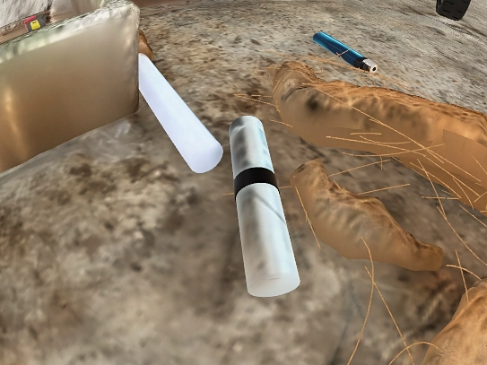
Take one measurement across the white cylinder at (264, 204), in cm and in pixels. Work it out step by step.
Real size ≈ 1.8 cm
Edges: (237, 210), (280, 201)
Size in the image = sqrt((280 - 237)^2 + (210 - 201)^2) = 44 px
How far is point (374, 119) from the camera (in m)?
0.128
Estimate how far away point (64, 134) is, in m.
0.152
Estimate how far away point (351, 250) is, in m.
0.114
